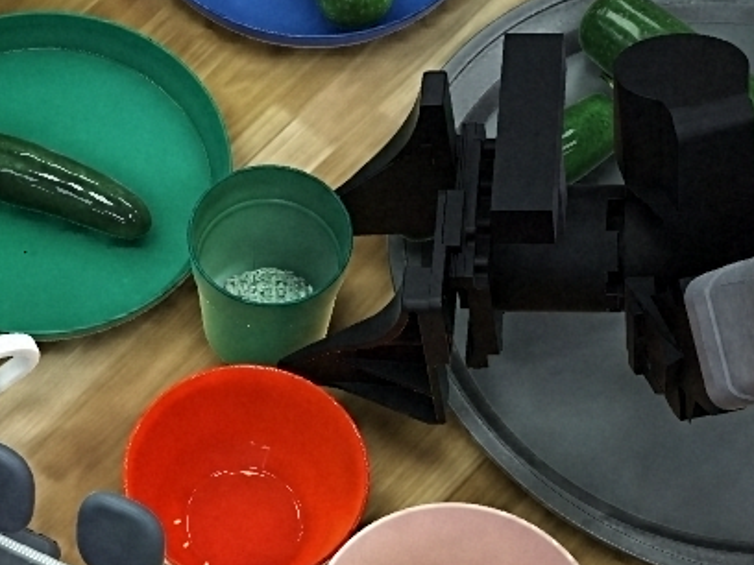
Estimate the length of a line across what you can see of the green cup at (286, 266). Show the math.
Physical size: about 6.9 cm
Endpoints: (192, 266), (347, 266)
Size in pixels = 347 - 192 = 155 px
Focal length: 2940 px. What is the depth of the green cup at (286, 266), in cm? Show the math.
Depth = focal length * physical size / size in pixels = 2940 * 6.9 / 155 = 130.9 cm
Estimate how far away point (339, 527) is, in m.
1.32
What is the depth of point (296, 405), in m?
1.34
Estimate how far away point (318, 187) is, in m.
1.34
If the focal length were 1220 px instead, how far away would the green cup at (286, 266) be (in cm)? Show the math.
Depth = focal length * physical size / size in pixels = 1220 * 6.9 / 155 = 54.3 cm
